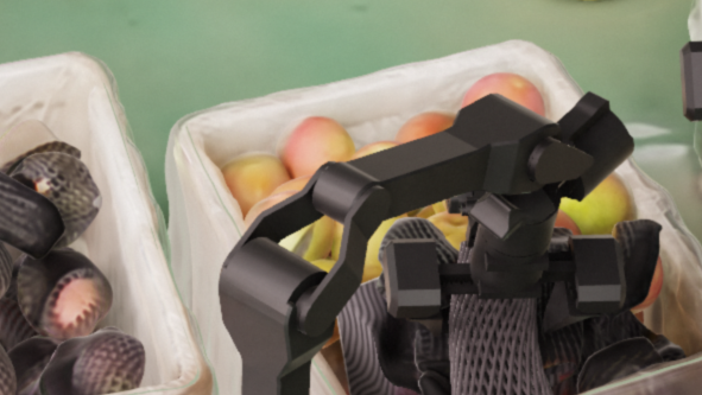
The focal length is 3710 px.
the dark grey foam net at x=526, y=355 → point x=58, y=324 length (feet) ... 1.5
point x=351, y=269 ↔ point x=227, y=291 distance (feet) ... 0.3
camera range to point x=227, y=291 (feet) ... 8.6
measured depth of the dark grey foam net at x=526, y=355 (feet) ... 9.7
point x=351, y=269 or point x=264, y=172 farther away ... point x=264, y=172
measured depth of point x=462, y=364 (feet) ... 9.7
